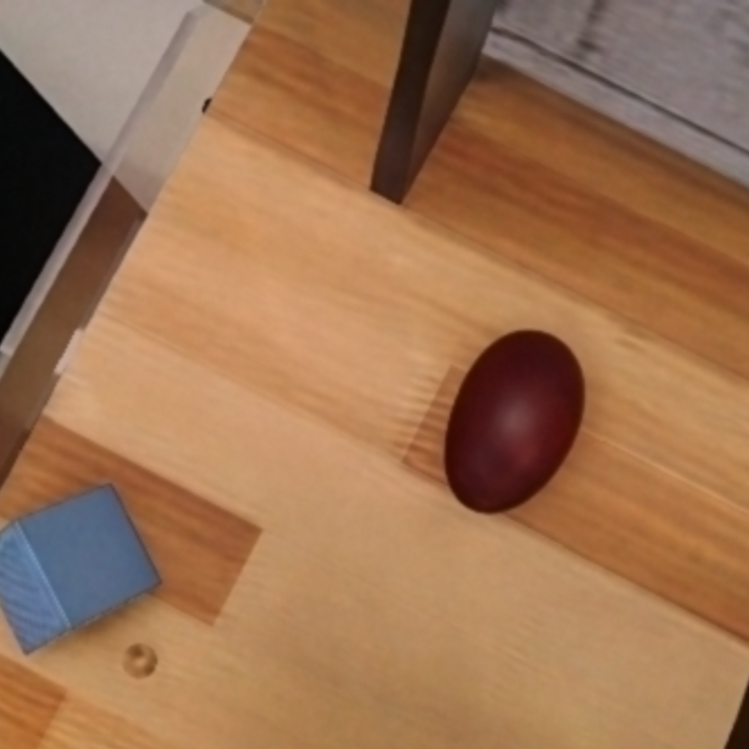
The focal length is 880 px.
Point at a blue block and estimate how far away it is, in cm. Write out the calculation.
Position in the image: (34, 567)
Edges: (39, 510), (94, 620)
Span in pixels = √((94 − 39)² + (620 − 510)²) = 123 px
Real span ≈ 3.0 cm
Depth = focal length × real span / span in pixels = 880 × 3.0 / 123 = 21.5 cm
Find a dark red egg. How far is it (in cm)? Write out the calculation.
Position in the image: (498, 408)
Edges: (478, 512), (549, 333)
Span in pixels = √((549 − 478)² + (512 − 333)²) = 193 px
Real span ≈ 4.9 cm
Depth = focal length × real span / span in pixels = 880 × 4.9 / 193 = 22.3 cm
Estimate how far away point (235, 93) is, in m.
0.235
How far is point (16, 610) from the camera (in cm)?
22.0
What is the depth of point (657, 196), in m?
0.234
